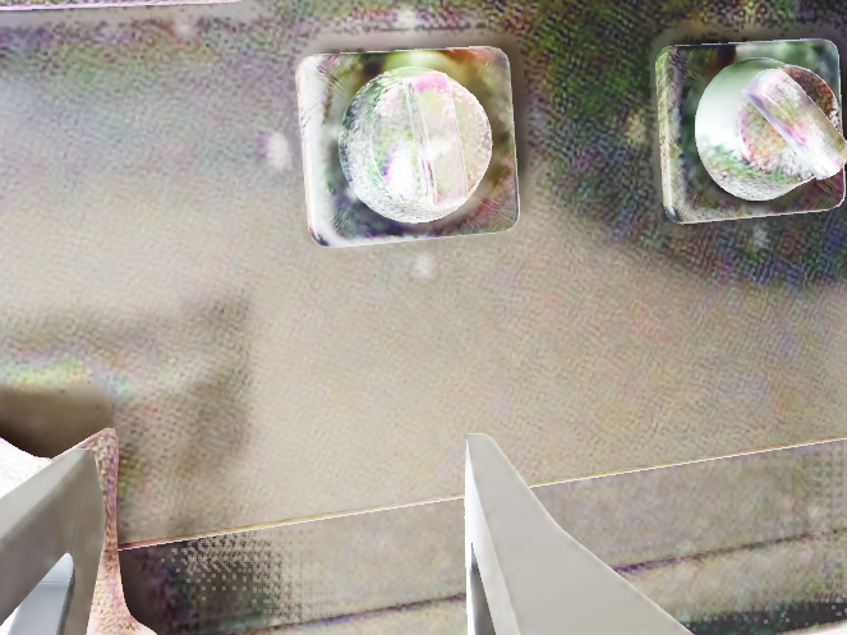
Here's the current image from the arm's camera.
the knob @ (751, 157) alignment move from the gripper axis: right by 102 millimeters / down by 17 millimeters
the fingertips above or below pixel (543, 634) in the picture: above
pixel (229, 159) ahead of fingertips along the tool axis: 125 millimeters
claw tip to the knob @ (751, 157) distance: 174 millimeters
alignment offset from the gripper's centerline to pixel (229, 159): left by 26 millimeters / down by 10 millimeters
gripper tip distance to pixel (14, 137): 136 millimeters
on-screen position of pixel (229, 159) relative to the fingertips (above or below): above
